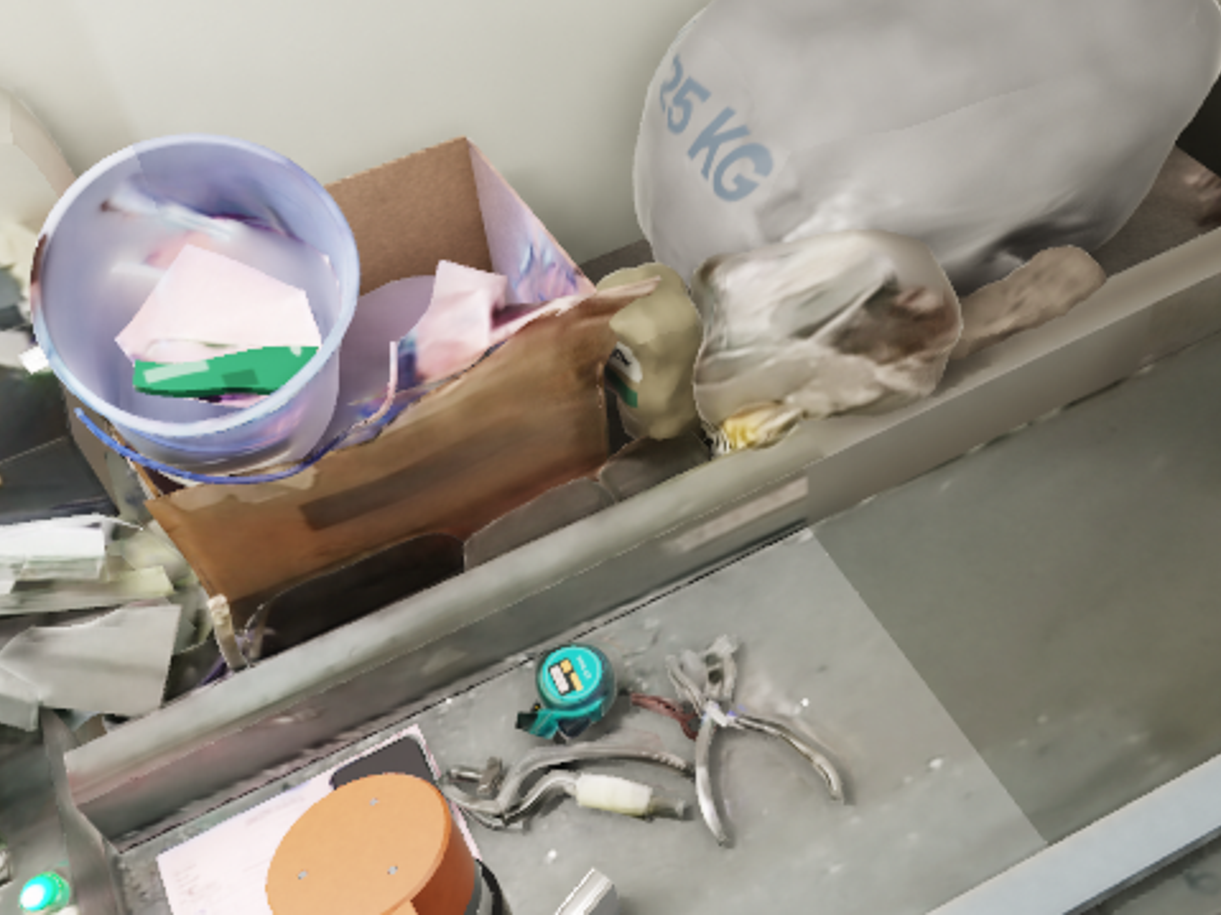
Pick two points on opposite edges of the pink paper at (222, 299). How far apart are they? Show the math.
Real size ≈ 12.3 cm
Edges: (140, 308), (305, 291)
Size in pixels = √((305 - 140)² + (308 - 291)²) = 166 px
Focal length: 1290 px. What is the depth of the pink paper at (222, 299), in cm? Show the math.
Distance from the camera = focal length · real size / size in pixels = 1290 · 12.3 / 166 = 95.6 cm
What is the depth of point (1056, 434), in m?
1.156
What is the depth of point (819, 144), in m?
1.039
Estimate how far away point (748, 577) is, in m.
1.082
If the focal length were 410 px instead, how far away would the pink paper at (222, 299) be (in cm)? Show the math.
Distance from the camera = focal length · real size / size in pixels = 410 · 12.3 / 166 = 30.4 cm
